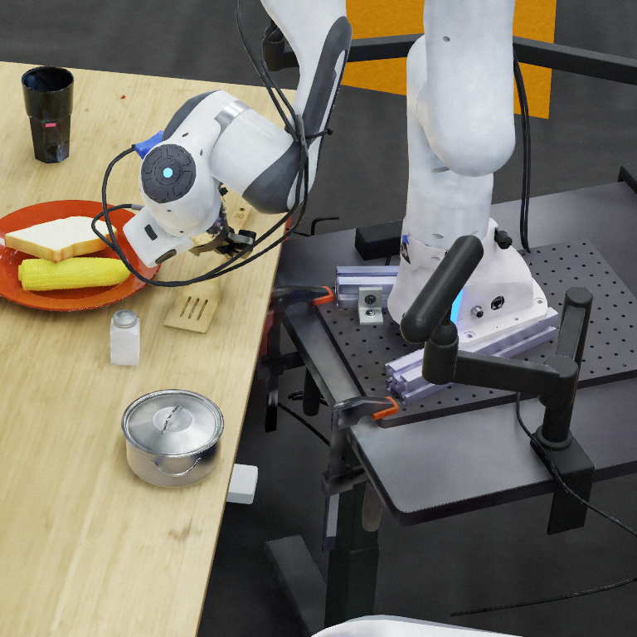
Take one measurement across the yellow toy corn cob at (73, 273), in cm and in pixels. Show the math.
Physical size ≈ 4.1 cm
Opposite edges: (73, 257), (74, 288)
Size in the image = √((74 - 73)² + (288 - 257)²) = 31 px
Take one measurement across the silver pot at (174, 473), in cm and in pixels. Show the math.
Physical size ≈ 10.8 cm
Opposite edges: (130, 466), (220, 454)
Size in the image = √((220 - 130)² + (466 - 454)²) = 91 px
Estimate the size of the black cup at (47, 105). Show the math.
Physical size ≈ 14.5 cm
Opposite edges: (47, 65), (47, 163)
Size in the image = 163 - 65 = 98 px
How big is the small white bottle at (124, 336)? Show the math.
Physical size ≈ 7.4 cm
Opposite edges: (124, 309), (124, 364)
Size in the image = 364 - 309 = 55 px
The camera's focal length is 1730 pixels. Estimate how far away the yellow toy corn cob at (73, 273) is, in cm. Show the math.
Distance = focal length · physical size / size in the image = 1730 · 4.1 / 31 = 228.8 cm
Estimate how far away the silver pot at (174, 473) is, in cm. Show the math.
Distance = focal length · physical size / size in the image = 1730 · 10.8 / 91 = 205.3 cm
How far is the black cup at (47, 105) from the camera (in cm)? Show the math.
Distance = focal length · physical size / size in the image = 1730 · 14.5 / 98 = 256.0 cm
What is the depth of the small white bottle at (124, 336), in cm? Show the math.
Distance = focal length · physical size / size in the image = 1730 · 7.4 / 55 = 232.8 cm
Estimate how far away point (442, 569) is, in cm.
310.7
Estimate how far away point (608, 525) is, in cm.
321.0
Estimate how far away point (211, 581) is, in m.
3.066
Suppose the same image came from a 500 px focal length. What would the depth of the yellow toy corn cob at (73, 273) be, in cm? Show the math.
Distance = focal length · physical size / size in the image = 500 · 4.1 / 31 = 66.1 cm
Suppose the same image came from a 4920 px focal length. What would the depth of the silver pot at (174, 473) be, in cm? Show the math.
Distance = focal length · physical size / size in the image = 4920 · 10.8 / 91 = 583.9 cm
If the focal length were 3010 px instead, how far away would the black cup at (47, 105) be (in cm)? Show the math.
Distance = focal length · physical size / size in the image = 3010 · 14.5 / 98 = 445.4 cm
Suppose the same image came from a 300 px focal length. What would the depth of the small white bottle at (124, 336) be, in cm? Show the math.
Distance = focal length · physical size / size in the image = 300 · 7.4 / 55 = 40.4 cm
